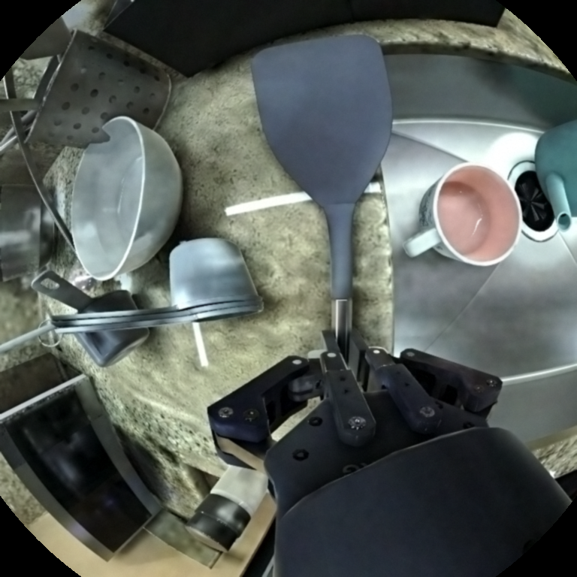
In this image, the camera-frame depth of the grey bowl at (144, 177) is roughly 135 mm.
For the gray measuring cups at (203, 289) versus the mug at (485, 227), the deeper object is the mug.
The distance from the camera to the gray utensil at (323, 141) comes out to 136 mm.
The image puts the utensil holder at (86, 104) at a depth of 113 mm.
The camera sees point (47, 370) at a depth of 354 mm.
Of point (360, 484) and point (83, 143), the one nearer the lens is point (360, 484).
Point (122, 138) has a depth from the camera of 175 mm.
